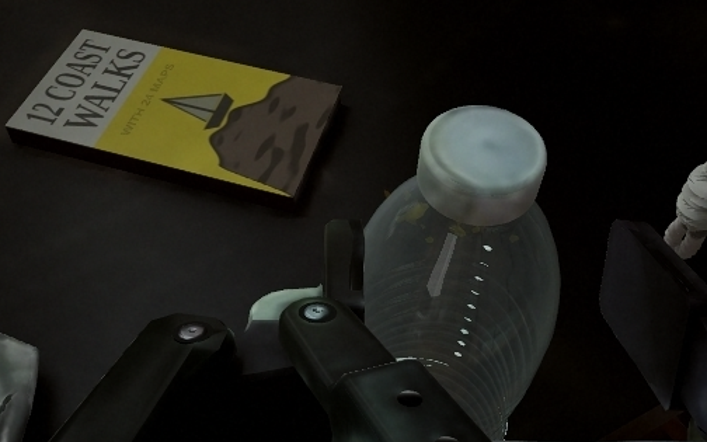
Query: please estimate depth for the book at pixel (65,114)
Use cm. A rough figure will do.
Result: 45 cm
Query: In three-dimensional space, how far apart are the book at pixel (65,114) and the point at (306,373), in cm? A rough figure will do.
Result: 38 cm
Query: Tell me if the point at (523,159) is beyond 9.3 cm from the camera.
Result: Yes
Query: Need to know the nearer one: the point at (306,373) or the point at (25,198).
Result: The point at (306,373)
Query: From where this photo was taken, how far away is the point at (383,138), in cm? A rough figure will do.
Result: 46 cm
